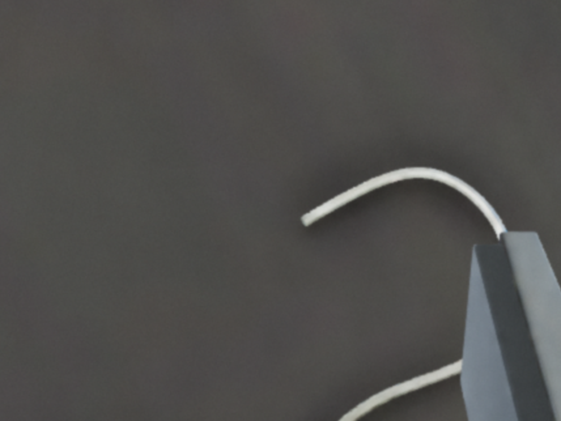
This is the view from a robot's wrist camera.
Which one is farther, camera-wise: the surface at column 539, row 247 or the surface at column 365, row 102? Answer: the surface at column 365, row 102
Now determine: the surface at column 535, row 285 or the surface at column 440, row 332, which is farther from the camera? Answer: the surface at column 440, row 332
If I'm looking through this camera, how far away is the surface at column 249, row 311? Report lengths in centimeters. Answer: 33.5 cm
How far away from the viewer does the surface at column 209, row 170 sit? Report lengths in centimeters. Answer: 34.5 cm
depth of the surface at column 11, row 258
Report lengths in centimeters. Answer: 33.7 cm
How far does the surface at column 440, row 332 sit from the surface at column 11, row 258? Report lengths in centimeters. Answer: 10.2 cm
